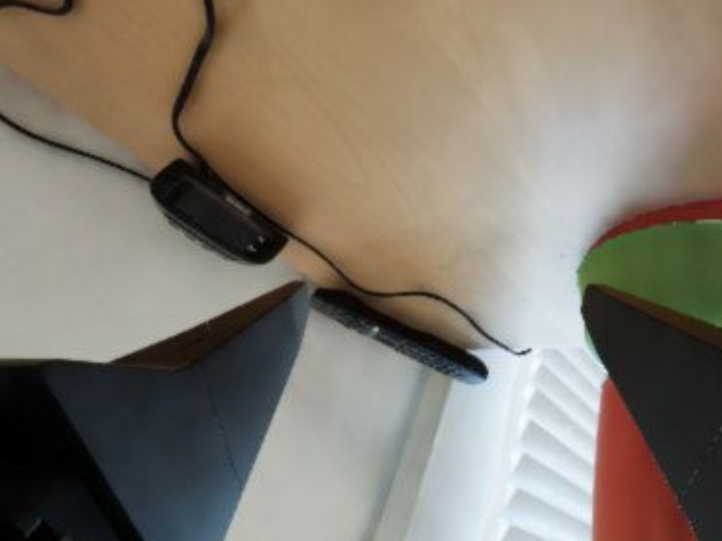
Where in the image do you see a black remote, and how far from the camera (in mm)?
(356,310), 370 mm

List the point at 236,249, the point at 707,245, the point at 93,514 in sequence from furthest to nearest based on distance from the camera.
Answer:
the point at 236,249 > the point at 707,245 > the point at 93,514

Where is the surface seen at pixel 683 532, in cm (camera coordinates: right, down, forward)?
(11.0, 8.9, 10.3)

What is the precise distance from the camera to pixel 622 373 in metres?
0.083

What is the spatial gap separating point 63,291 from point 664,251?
40.4cm

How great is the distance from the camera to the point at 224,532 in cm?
7.6

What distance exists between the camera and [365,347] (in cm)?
44.8

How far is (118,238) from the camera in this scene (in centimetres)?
34.1

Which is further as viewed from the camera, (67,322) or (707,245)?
(67,322)

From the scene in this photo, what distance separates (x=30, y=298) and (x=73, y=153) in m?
0.124

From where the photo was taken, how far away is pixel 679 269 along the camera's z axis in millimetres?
136

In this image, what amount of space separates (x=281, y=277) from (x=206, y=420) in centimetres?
34.6

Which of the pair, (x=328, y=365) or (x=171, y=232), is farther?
(x=328, y=365)

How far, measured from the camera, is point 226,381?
74mm

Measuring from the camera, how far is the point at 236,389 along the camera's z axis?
3.04 inches

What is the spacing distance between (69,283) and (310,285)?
205 mm

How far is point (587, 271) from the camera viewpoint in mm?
185

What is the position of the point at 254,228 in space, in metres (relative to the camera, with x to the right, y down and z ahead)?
(-0.084, -0.033, 0.314)
